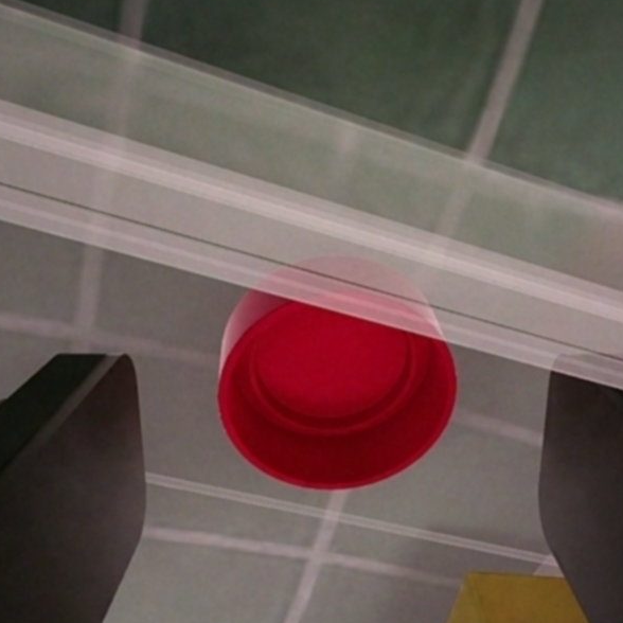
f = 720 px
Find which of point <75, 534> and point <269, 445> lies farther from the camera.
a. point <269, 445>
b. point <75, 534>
a.

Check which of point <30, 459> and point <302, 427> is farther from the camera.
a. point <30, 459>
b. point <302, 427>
b.

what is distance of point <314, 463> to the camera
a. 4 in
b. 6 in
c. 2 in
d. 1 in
a.

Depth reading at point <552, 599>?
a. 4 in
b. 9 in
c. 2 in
a.

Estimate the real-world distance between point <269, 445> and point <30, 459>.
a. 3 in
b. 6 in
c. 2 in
c.

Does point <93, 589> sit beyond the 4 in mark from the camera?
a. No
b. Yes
a.

